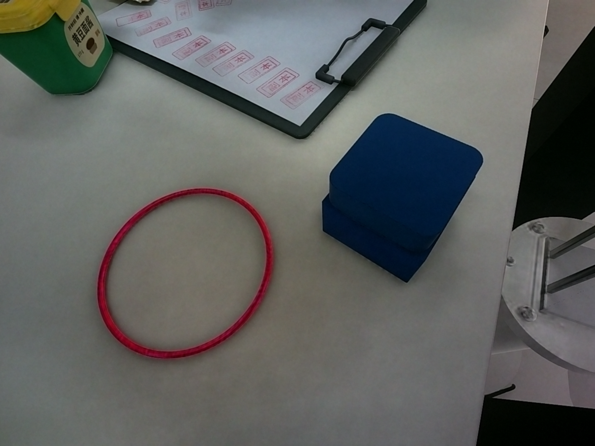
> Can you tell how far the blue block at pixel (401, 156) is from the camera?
0.155 meters
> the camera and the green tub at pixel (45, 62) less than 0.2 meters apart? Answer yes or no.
No
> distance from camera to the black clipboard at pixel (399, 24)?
0.292 meters
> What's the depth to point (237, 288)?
0.189 meters
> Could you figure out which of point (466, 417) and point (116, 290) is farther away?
Point (116, 290)
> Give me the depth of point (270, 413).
0.156 meters
